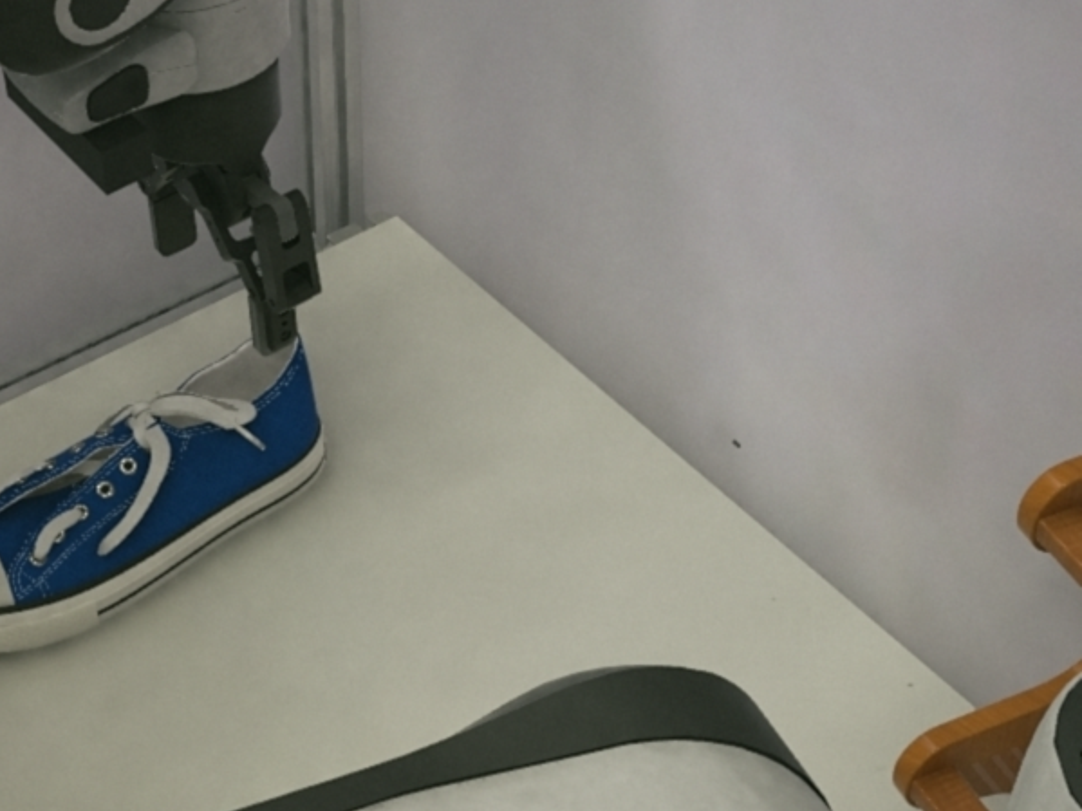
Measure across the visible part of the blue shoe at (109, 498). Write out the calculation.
Actual span ≈ 8.5 cm
Edge pixels: (75, 443), (162, 583)
Span in pixels = √((162 − 75)² + (583 − 443)²) = 165 px
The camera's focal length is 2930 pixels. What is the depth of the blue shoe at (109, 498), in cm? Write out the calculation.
Depth = focal length × actual span / span in pixels = 2930 × 8.5 / 165 = 150.9 cm
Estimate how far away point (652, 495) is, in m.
1.558
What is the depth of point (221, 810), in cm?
140.6
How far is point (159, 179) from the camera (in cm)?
141.5
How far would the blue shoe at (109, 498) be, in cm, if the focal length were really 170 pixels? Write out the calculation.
Depth = focal length × actual span / span in pixels = 170 × 8.5 / 165 = 8.8 cm
